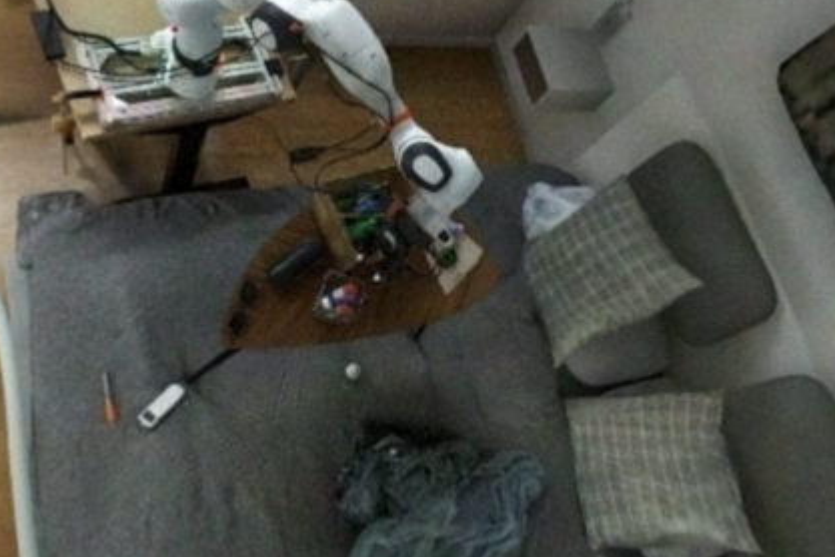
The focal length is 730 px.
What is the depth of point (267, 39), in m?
1.440
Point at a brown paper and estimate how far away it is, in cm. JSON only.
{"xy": [447, 279], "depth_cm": 187.9}
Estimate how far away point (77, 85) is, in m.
1.928
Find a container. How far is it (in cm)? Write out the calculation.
Position in the image: (335, 321)
Edges: (332, 323), (348, 274)
Size in the image = √((348 - 332)² + (323 - 274)²) = 52 px
Physical size ≈ 11.9 cm
Depth = focal length × physical size / size in the image = 730 × 11.9 / 52 = 167.1 cm
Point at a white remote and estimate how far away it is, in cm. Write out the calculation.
Position in the image: (175, 397)
Edges: (142, 423), (181, 387)
Size in the image = √((181 - 142)² + (423 - 387)²) = 53 px
Physical size ≈ 13.9 cm
Depth = focal length × physical size / size in the image = 730 × 13.9 / 53 = 191.5 cm
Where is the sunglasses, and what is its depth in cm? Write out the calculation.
Position in the image: (245, 295)
Edges: (233, 334), (254, 282)
Size in the image = √((254 - 233)² + (334 - 282)²) = 56 px
Physical size ≈ 13.0 cm
Depth = focal length × physical size / size in the image = 730 × 13.0 / 56 = 169.5 cm
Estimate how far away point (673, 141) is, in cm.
244.8
